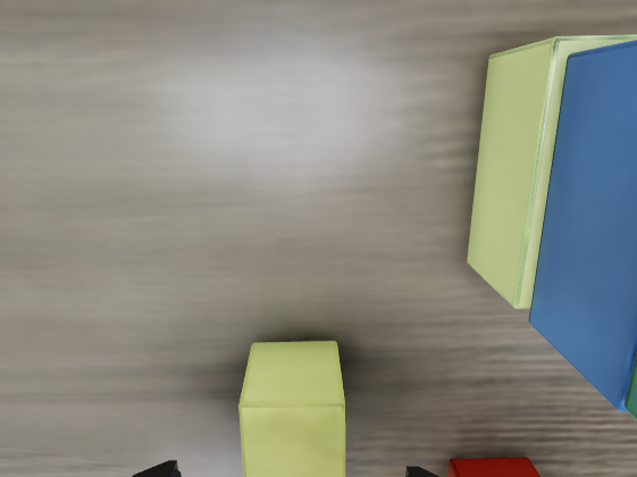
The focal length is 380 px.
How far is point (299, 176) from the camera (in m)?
0.111
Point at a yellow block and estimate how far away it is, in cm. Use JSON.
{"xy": [290, 454], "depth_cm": 10.3}
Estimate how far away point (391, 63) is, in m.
0.103
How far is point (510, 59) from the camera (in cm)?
9.1
